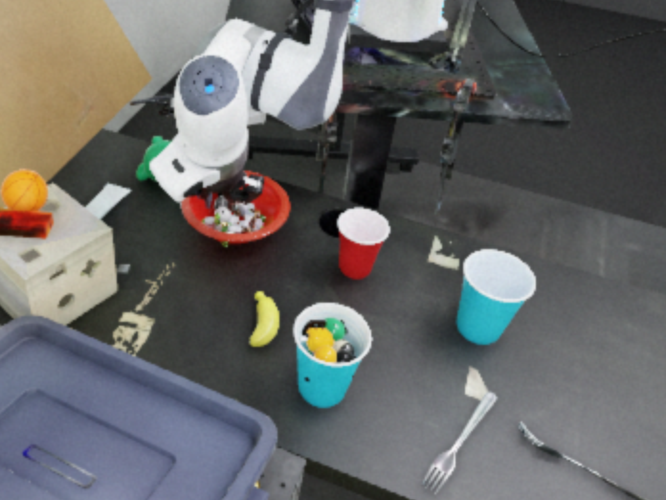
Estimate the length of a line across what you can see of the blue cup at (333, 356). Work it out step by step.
Actual size ≈ 12.6 cm
Edge pixels: (329, 302), (338, 401)
Apparent size = sqrt((338 - 329)^2 + (401 - 302)^2) = 99 px
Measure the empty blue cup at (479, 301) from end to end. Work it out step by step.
Actual size ≈ 12.9 cm
Edge pixels: (459, 329), (513, 256)
Apparent size = sqrt((513 - 459)^2 + (329 - 256)^2) = 91 px
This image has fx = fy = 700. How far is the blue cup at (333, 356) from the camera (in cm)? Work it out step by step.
Depth = focal length * actual size / apparent size = 700 * 12.6 / 99 = 89.1 cm
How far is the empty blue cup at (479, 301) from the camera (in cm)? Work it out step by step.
Depth = focal length * actual size / apparent size = 700 * 12.9 / 91 = 99.2 cm
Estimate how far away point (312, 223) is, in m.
1.19
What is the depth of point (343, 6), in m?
0.79
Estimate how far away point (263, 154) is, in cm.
257.1
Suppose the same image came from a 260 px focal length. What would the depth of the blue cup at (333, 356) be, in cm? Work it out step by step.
Depth = focal length * actual size / apparent size = 260 * 12.6 / 99 = 33.1 cm
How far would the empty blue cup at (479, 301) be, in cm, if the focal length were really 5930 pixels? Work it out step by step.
Depth = focal length * actual size / apparent size = 5930 * 12.9 / 91 = 840.6 cm
